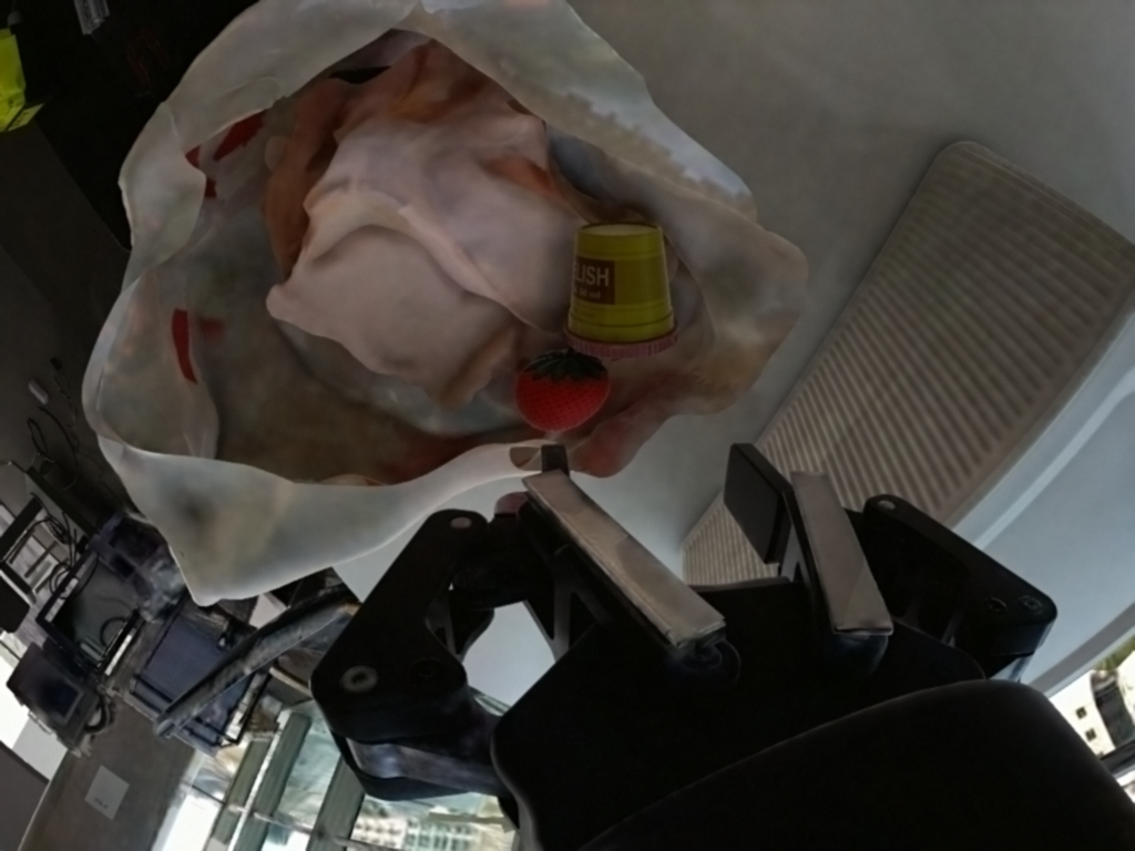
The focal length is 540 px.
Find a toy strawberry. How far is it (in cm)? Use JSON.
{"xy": [556, 390], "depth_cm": 23.8}
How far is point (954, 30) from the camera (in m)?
0.18
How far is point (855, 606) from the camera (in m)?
0.07
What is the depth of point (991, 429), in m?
0.16
